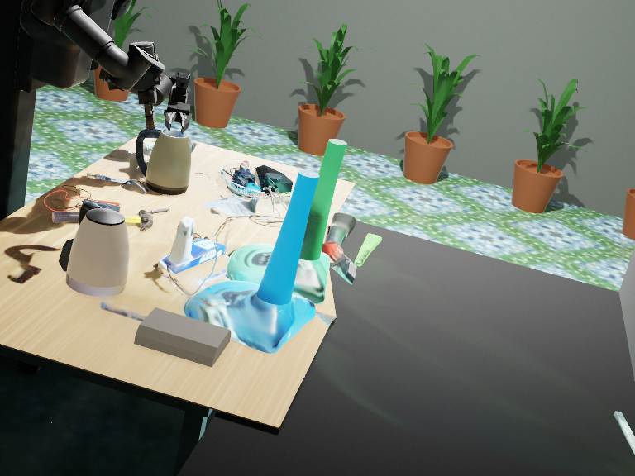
(1) Say which is more distant from the camera: the kettle at pixel (83, 263) or the blue-grey cloth at pixel (239, 208).
Solution: The blue-grey cloth is more distant.
(2) Which is farther away in this picture, the grey-brown case at pixel (202, 343) or the spot at (64, 7)?
Solution: The farther one is the spot at (64, 7).
(3) what is distance of the spot at (284, 343) to the camera
[metres]
Solution: Approximately 2.68 meters.
(4) Need depth of the spot at (13, 49) from the camera. [metres]
Solution: Depth: 3.27 meters.
(5) In the actual world, the spot at (13, 49) is how far from the blue-grey cloth at pixel (239, 208) in metres?
Solution: 0.90 meters
(6) depth check: the spot at (255, 311) vs the spot at (87, 173), which is farther
Solution: The spot at (87, 173) sits farther back.
(7) What's the distance from my viewpoint to the spot at (315, 196) in metres?
Solution: I'd estimate 2.97 meters.
(8) Give me the depth of the spot at (138, 155). [metres]
Solution: Depth: 3.50 meters.
